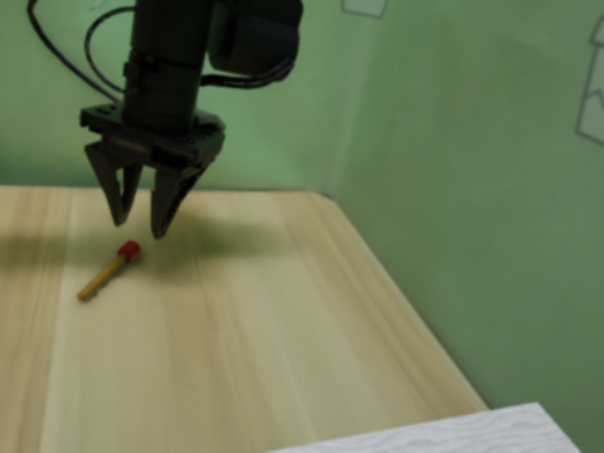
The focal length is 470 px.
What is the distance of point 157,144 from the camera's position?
36.3cm

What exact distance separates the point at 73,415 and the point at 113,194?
17.8cm

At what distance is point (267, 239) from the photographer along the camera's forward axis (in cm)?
54.2

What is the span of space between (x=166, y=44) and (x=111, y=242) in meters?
0.219

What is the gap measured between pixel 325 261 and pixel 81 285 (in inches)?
9.88

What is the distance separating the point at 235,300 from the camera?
44.0cm

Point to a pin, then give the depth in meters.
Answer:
(134, 248), 0.448 meters

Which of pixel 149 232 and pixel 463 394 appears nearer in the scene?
pixel 463 394

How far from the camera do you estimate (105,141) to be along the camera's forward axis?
1.212 feet

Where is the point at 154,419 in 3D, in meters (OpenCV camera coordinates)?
(-0.100, 0.130, 0.317)

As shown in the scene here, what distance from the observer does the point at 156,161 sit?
370mm

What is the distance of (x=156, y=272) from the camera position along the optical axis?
448 mm

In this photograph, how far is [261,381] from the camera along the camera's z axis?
36.5 centimetres

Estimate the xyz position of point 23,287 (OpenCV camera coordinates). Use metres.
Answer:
(-0.235, 0.051, 0.392)

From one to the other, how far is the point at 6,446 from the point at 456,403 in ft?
1.064

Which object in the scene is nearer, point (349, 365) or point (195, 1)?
point (195, 1)

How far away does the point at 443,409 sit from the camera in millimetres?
383

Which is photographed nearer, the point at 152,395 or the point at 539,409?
the point at 539,409
